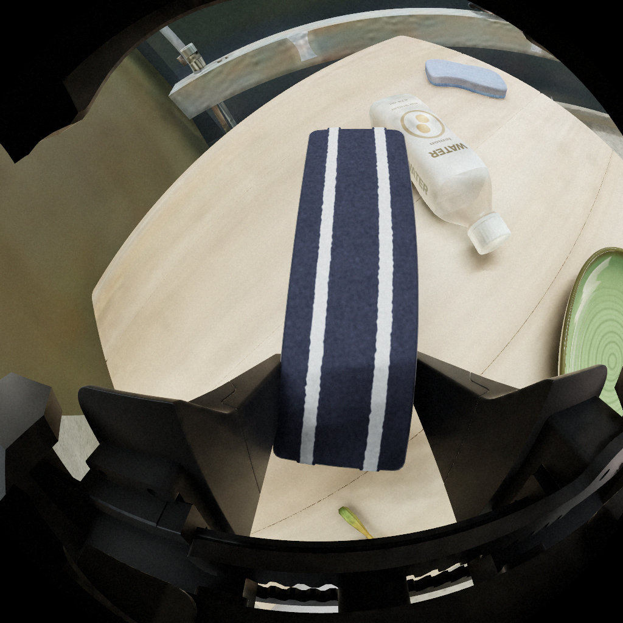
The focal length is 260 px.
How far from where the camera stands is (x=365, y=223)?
9.9 cm

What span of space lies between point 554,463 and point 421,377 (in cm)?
5.9

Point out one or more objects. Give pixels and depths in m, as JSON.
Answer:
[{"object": "navy blue striped block", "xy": [372, 231], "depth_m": 0.098}, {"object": "white plastic bottle", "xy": [434, 166], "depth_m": 0.159}, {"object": "blue sponge", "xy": [488, 82], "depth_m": 0.195}]

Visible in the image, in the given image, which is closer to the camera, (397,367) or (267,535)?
(397,367)

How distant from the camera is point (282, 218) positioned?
25.3cm

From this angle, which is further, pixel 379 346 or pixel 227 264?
pixel 227 264

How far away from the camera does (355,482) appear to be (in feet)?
0.595

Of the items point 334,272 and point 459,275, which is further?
point 459,275

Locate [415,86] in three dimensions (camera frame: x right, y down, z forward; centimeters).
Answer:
(14.6, -31.6, 24.6)

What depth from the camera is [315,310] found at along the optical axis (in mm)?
95

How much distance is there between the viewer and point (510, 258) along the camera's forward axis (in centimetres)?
17.9

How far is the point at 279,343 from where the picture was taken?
0.226m

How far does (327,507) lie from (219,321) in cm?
20.5

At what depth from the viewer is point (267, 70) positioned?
494 millimetres

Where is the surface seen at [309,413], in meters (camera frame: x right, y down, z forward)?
(-0.001, 0.037, 0.088)

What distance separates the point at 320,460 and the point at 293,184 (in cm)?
26.2

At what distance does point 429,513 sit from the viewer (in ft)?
0.510

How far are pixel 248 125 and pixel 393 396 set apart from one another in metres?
0.407
